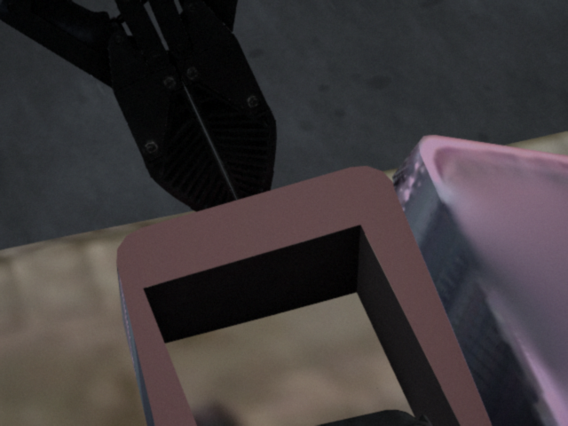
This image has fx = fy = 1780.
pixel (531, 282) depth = 24.5in.
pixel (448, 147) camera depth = 25.9in.
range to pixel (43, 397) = 25.2in.
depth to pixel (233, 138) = 26.0in.
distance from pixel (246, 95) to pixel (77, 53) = 2.5in.
